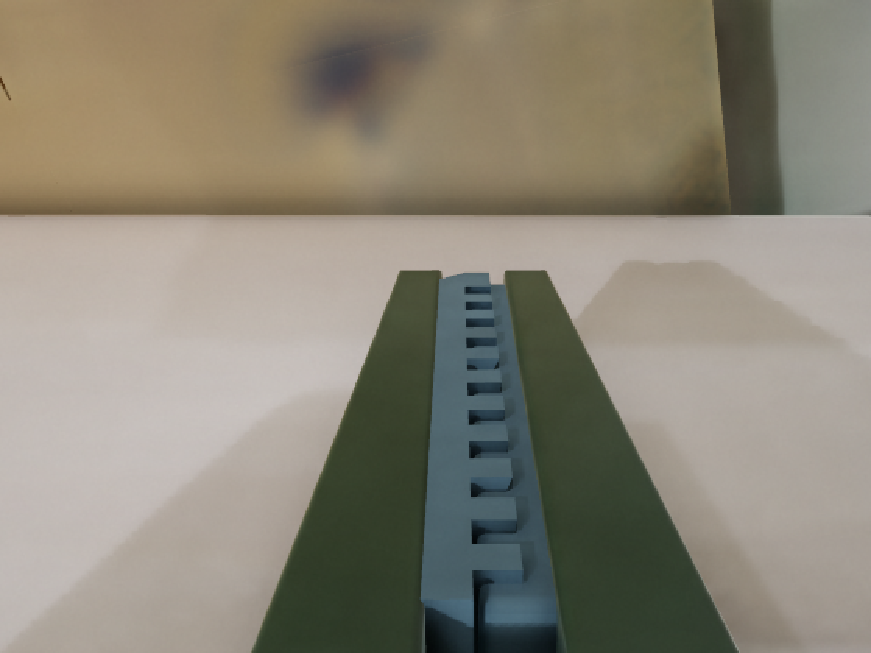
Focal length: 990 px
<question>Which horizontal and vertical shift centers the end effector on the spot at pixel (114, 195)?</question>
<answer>Move 0.055 meters to the left and 0.003 meters up to align with the spot at pixel (114, 195).</answer>
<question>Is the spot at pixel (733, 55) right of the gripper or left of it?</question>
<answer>Confirmed: right.</answer>
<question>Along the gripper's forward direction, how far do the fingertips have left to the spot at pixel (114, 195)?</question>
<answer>0.076 meters more.</answer>
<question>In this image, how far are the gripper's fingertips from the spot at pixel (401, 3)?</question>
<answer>It's 0.077 meters.</answer>
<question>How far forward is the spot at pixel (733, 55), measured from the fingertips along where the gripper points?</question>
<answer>About 0.119 meters along the axis.</answer>
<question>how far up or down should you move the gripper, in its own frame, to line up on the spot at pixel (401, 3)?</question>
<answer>In gripper coordinates, the vertical correction needed to align with the spot at pixel (401, 3) is 0.031 meters up.</answer>
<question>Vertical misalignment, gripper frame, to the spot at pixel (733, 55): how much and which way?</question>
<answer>0.022 meters up relative to the gripper axis.</answer>
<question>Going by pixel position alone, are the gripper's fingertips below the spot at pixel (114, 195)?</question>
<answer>Yes.</answer>
